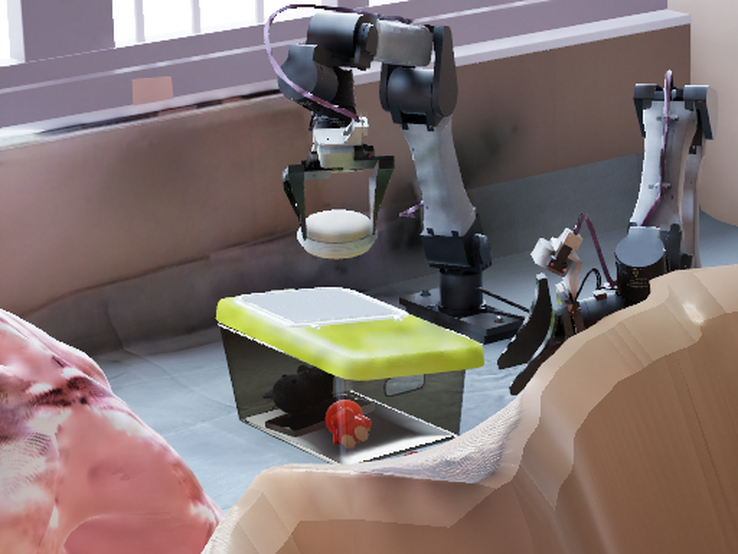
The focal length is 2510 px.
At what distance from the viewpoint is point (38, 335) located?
2683 mm

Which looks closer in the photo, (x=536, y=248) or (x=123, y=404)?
(x=123, y=404)

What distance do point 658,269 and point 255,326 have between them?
0.566 m

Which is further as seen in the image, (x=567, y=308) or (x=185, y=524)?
(x=567, y=308)

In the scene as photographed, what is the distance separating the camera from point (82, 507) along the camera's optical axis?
258.2 cm

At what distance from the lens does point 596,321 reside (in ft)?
9.669

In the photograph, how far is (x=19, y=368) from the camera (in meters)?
2.588

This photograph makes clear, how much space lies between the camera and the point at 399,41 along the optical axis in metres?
3.331

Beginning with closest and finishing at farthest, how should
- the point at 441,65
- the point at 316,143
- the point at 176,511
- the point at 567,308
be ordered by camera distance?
the point at 176,511 → the point at 567,308 → the point at 316,143 → the point at 441,65

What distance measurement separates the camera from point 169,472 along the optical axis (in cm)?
260.2

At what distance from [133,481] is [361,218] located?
762 millimetres

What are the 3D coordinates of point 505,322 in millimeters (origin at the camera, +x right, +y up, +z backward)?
(194, -65, -3575)

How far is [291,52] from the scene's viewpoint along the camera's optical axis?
123.69 inches

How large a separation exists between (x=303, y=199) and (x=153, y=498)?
695 mm

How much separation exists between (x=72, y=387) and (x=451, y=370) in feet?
2.084

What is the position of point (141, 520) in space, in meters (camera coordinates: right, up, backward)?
(-0.237, -0.254, -2.621)

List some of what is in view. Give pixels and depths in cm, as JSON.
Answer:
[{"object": "green lid", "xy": [323, 333], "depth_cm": 312.5}, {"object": "beige round container", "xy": [342, 232], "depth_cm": 322.2}]

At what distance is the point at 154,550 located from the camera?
263.2 centimetres
